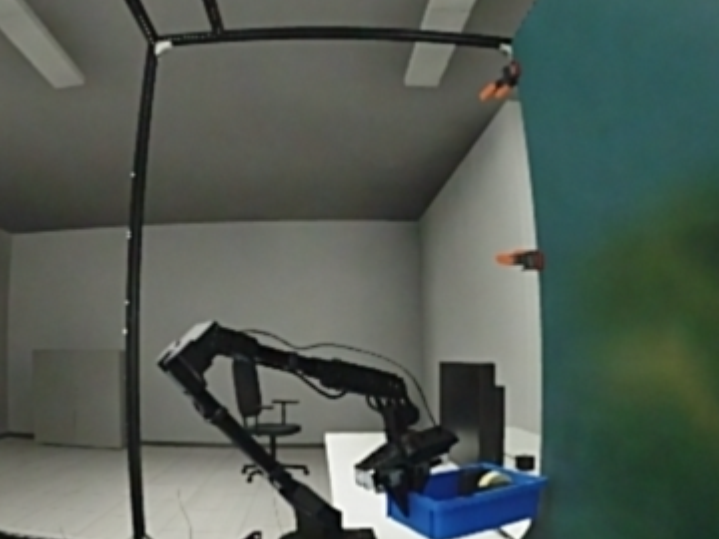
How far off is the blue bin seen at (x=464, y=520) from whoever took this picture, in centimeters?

The depth is 73.8 centimeters.

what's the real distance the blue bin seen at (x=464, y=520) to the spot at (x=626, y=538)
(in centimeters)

25.9 centimeters

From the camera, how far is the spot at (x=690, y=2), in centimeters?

That's 45.3 centimeters.

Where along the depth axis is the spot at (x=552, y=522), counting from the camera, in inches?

I'd say 30.7 inches.

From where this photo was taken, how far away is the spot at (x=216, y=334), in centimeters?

Around 62.8 centimeters.

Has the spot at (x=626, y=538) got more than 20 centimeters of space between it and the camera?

Yes

